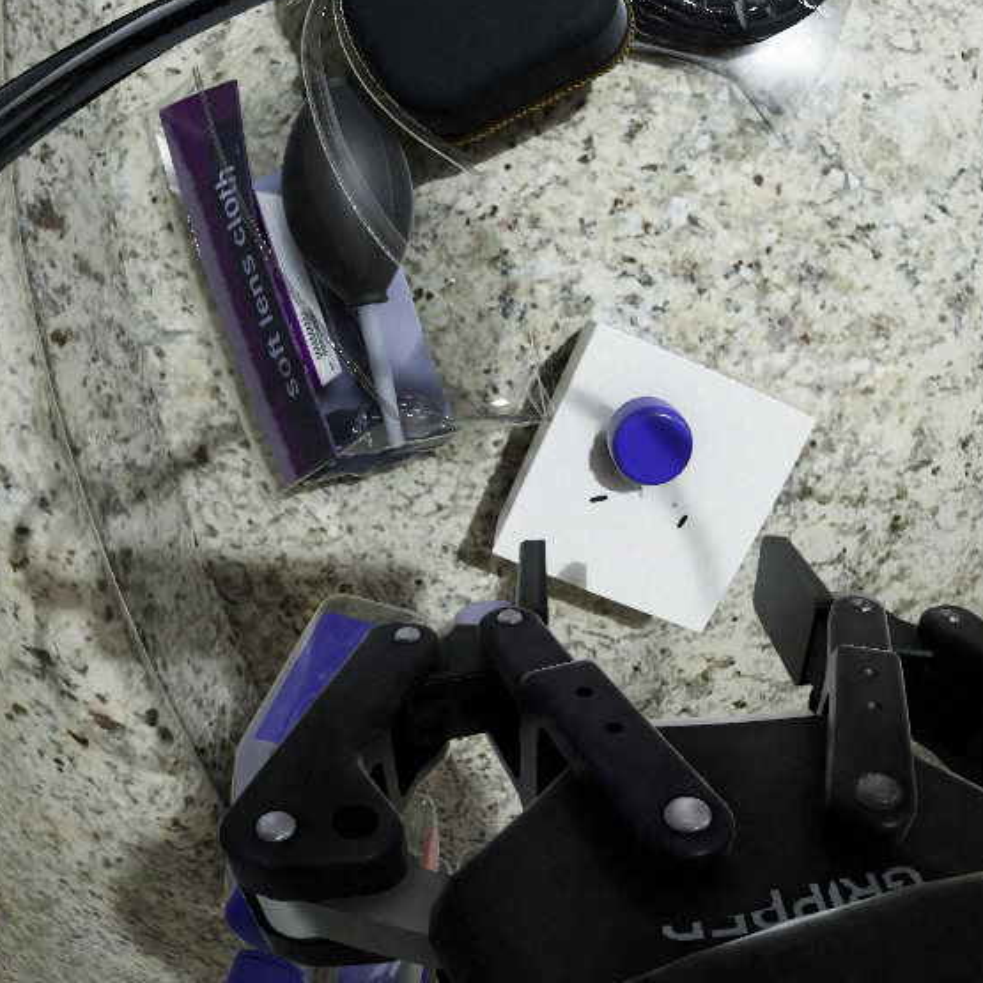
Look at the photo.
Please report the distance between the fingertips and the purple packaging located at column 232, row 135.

about 19.7 centimetres

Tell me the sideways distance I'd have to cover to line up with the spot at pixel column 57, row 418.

21.3 centimetres left

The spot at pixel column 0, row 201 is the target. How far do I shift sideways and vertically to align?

22.7 centimetres left / 11.6 centimetres up

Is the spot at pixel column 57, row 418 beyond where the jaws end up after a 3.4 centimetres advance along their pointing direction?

yes

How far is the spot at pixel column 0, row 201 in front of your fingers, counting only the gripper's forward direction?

about 4.2 centimetres

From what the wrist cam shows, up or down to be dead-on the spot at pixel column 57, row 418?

up

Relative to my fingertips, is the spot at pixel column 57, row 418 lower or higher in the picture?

higher

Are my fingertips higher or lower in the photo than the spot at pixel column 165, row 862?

higher

